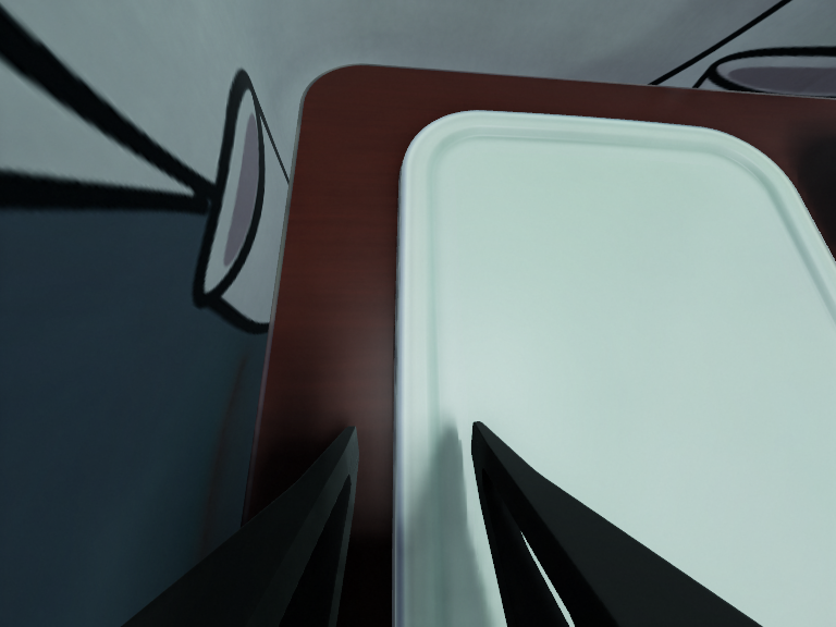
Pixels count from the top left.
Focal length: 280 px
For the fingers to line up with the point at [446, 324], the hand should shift 1.7 cm right.
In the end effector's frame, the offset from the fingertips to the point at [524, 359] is 5.2 cm right, 1.0 cm up and 3.4 cm forward.
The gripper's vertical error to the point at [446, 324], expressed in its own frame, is 2.5 cm up.
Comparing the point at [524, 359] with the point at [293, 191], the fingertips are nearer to the point at [524, 359].
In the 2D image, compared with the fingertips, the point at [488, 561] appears lower.
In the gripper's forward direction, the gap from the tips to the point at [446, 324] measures 4.4 cm.
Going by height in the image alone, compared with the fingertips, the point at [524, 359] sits higher.
